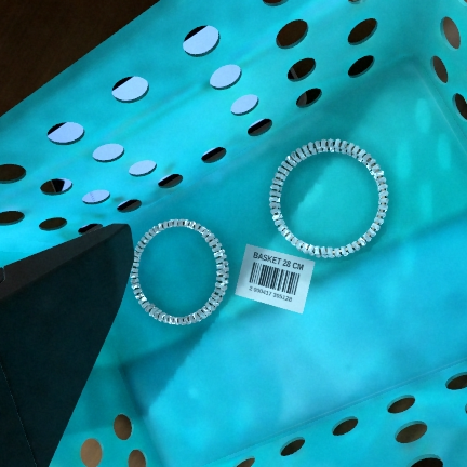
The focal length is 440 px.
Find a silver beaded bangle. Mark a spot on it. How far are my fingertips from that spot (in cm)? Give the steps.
Where the fingertips would meet: pixel (300, 245), depth ~ 11.2 cm
Silver beaded bangle: pixel (216, 247), depth ~ 25.4 cm
Ahead = object depth - fingertip depth = 25.4 - 11.2 = 14.2 cm
Right of the fingertips ~ -3.3 cm
Down from the fingertips ~ 0.5 cm
Distance = sqrt(ahead**2 + right**2 + down**2) = sqrt(14.2**2 + (-3.3)**2 + 0.5**2) = 14.6 cm
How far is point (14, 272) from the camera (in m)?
0.076
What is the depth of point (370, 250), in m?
0.241
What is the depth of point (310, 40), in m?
0.196
